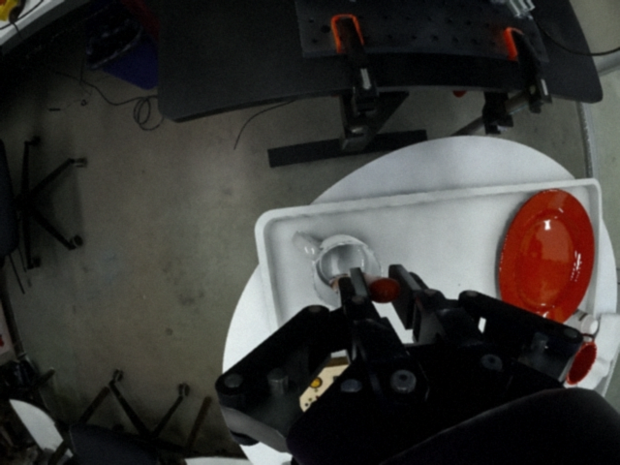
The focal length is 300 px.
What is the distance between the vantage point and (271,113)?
44.20 inches

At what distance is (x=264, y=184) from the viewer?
1.149m

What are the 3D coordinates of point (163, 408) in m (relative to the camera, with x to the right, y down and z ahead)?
(-0.779, 0.933, 1.261)

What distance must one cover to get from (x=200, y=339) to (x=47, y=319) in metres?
1.062

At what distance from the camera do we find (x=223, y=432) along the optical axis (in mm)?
1266

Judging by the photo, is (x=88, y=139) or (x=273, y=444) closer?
(x=273, y=444)

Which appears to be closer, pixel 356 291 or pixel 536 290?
pixel 356 291

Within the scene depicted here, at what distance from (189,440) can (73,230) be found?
114.2 cm

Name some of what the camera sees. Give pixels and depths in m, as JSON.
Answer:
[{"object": "office chair", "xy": [84, 444], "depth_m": 0.798}, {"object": "red plate", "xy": [557, 260], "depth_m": 0.414}, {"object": "desk chair", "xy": [7, 223], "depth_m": 0.746}]

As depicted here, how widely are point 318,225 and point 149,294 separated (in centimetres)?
111.3

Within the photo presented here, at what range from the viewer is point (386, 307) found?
428 mm

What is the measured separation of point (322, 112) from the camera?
1120mm

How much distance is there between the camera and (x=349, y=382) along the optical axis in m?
0.078

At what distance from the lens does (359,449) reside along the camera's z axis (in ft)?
0.177

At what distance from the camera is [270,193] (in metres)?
1.152

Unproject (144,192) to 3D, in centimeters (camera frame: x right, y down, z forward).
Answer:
(-72.0, -17.5, 115.9)

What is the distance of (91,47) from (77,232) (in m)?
0.882

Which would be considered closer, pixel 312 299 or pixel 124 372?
pixel 312 299
